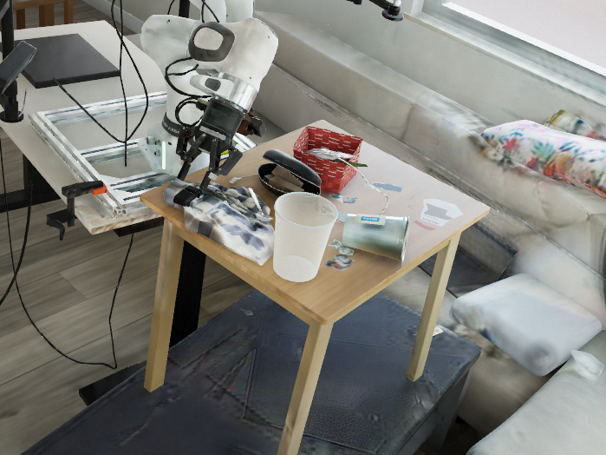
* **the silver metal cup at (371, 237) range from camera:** 1.61 meters
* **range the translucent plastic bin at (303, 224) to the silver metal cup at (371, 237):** 0.14 meters
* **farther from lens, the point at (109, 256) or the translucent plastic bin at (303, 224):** the point at (109, 256)
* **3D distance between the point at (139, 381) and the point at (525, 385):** 1.06 meters
